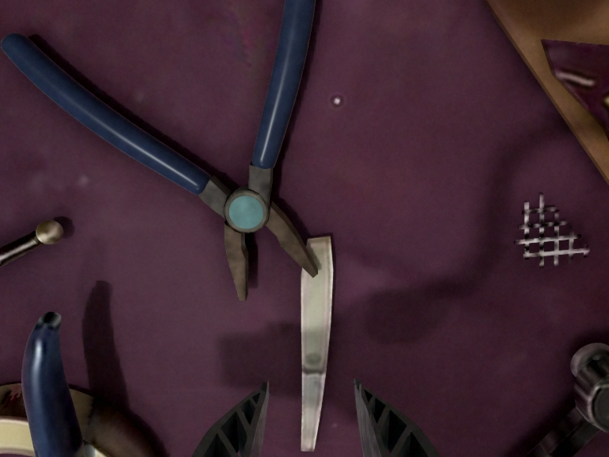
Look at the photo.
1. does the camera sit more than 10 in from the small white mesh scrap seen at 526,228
no
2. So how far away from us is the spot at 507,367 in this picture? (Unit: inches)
8.0 in
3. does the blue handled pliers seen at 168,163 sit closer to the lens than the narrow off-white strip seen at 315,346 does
yes
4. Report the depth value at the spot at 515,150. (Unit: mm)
172 mm
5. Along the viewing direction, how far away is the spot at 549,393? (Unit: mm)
206 mm
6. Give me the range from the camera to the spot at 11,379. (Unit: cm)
20.4 cm
